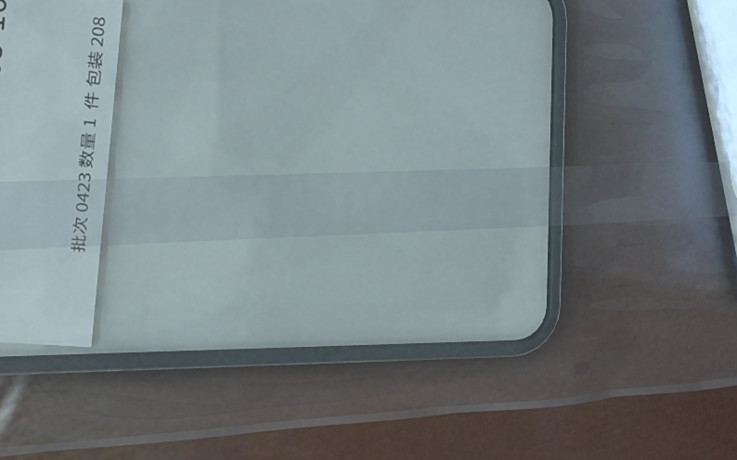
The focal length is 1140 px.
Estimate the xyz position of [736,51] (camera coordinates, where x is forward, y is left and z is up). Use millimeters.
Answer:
(229, -73, 35)

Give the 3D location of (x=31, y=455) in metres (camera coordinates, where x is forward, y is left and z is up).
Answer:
(0.208, 0.062, -0.041)

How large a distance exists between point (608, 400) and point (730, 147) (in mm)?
58

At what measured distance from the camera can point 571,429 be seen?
240 mm

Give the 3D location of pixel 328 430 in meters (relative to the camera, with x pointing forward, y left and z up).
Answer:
(0.225, 0.008, -0.039)

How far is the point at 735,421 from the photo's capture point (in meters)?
0.252

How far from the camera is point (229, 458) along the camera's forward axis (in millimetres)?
219

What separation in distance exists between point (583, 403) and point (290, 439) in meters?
0.063

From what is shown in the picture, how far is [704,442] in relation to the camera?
0.819 feet

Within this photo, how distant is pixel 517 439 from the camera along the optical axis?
23.7 centimetres

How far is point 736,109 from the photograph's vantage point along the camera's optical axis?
23.4 cm

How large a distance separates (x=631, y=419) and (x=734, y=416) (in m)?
0.025

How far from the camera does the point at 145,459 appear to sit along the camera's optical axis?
21.4 cm

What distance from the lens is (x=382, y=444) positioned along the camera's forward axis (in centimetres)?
22.8

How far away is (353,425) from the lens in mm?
226
